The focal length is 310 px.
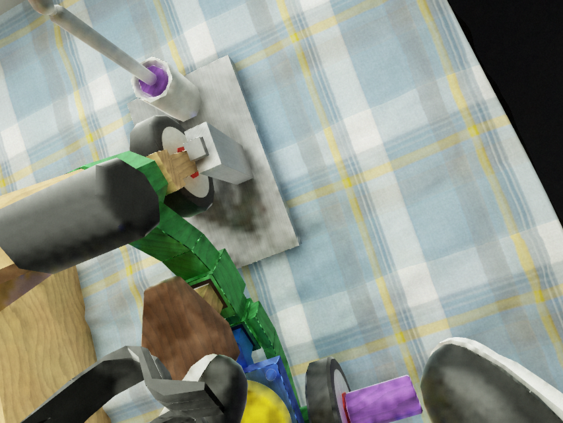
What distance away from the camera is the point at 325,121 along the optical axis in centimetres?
21.3

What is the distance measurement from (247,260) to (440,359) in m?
0.144

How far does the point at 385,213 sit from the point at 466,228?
52 millimetres

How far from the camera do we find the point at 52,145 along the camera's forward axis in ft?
0.864

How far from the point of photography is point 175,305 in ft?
0.395

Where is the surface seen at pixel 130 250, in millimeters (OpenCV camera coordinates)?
(-116, 30, 246)

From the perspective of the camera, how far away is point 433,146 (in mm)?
196

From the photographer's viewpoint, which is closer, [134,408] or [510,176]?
[510,176]

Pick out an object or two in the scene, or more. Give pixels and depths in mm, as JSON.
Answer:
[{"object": "purple-handled rod", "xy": [152, 80], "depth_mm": 185}, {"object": "handlebar", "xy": [120, 215], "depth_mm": 51}]

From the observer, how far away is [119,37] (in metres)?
0.251

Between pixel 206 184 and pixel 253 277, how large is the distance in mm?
77

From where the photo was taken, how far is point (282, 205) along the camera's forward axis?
0.206 metres

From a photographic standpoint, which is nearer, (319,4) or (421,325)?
(421,325)

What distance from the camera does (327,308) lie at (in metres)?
0.209

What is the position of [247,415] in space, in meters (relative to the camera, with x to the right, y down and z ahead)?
(-0.015, 0.090, 0.136)

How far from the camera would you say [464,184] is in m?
0.191

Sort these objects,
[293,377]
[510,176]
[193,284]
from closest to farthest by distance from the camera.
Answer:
1. [193,284]
2. [510,176]
3. [293,377]

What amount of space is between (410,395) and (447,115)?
168 millimetres
